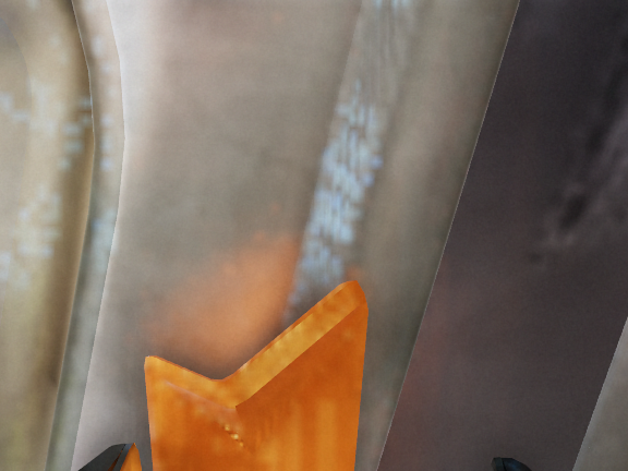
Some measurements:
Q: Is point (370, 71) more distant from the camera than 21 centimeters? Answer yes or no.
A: no
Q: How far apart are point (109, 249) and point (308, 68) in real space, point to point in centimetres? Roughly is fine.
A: around 3 centimeters
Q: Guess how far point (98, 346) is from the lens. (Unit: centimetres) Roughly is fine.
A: around 10 centimeters
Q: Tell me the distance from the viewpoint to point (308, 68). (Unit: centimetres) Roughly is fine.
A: around 9 centimeters
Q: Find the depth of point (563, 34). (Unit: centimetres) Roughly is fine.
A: around 10 centimeters
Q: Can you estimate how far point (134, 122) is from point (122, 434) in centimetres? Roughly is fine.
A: around 4 centimeters
